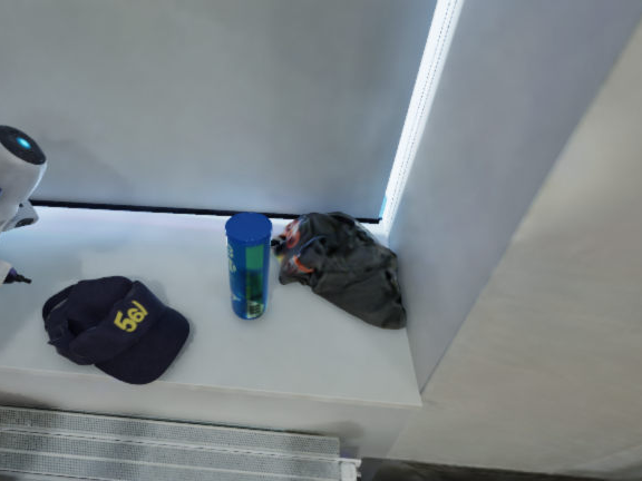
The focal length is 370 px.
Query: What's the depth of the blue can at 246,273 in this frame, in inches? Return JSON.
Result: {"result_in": 24.5}
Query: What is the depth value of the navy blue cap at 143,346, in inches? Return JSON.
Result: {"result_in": 23.6}
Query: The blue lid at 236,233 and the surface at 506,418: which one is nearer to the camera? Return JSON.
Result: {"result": "blue lid at 236,233"}
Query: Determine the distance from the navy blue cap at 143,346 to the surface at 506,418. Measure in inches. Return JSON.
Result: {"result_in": 25.5}
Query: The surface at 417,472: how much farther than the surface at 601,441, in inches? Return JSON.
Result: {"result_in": 5.0}
